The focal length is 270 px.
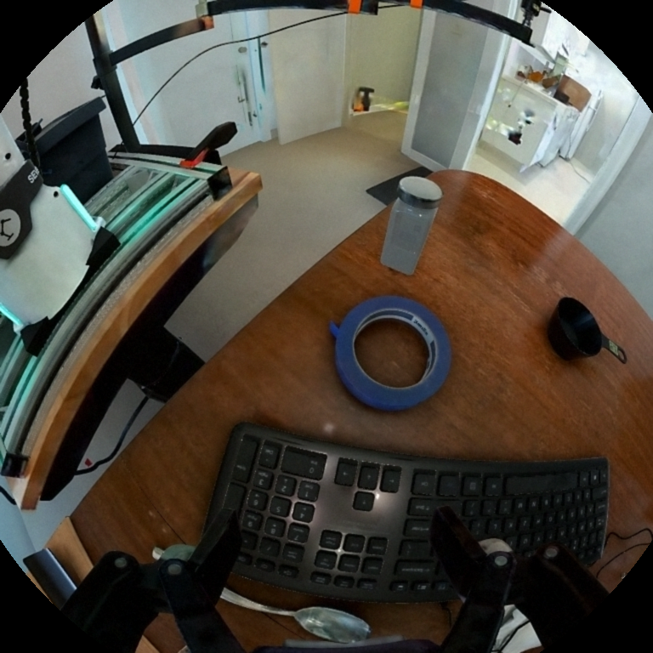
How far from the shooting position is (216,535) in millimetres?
72

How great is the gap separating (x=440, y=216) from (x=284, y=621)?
529 millimetres

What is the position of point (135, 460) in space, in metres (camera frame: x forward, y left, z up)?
(0.202, 0.195, -0.137)

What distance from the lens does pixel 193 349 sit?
106.8 centimetres

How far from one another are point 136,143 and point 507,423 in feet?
2.54

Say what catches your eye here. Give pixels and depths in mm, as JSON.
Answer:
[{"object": "jar", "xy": [415, 223], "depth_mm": 234}, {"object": "small black container", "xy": [577, 339], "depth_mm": 260}, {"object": "blue tape roll", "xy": [398, 314], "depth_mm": 260}, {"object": "silver spoon", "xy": [327, 622], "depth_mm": 133}]

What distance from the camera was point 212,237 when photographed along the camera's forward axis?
13.67 inches

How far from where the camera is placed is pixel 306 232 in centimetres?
137.4

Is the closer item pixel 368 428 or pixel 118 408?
pixel 368 428

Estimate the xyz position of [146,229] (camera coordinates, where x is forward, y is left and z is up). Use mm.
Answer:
(250, 210, 113)

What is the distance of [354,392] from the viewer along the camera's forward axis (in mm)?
227

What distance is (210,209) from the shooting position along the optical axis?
318mm

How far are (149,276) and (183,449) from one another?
0.20 meters

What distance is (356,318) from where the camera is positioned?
249mm

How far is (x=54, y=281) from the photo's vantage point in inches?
6.75

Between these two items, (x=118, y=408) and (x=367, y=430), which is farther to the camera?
(x=118, y=408)

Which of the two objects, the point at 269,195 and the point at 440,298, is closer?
the point at 440,298

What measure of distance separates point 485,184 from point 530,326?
31.8cm
